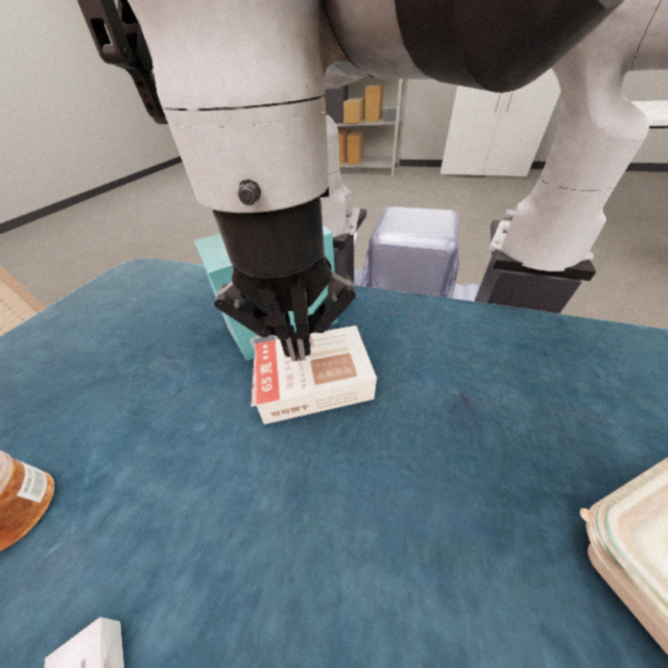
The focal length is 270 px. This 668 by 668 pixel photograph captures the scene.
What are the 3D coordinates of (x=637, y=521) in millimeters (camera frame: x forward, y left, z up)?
(208, -233, -144)

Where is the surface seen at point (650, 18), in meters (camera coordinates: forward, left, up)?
(0.320, -0.374, 0.373)

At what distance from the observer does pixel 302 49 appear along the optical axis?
0.12m

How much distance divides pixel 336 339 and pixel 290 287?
164mm

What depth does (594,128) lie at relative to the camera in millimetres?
394

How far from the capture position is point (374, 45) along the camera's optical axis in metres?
0.13

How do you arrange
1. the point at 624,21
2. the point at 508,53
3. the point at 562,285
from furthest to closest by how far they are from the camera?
the point at 562,285 > the point at 624,21 > the point at 508,53

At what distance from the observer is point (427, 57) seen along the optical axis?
0.12 metres

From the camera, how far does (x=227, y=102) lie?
119 mm

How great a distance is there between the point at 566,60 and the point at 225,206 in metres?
0.56

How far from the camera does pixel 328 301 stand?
0.846 ft

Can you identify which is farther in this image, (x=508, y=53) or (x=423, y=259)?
(x=423, y=259)

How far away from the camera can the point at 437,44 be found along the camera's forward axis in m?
0.10

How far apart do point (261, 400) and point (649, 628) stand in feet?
1.22

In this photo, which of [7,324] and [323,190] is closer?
[323,190]

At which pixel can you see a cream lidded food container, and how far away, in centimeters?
(636, 606), 20.7 centimeters

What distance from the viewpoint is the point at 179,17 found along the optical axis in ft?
0.34

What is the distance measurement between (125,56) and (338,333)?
0.34 metres
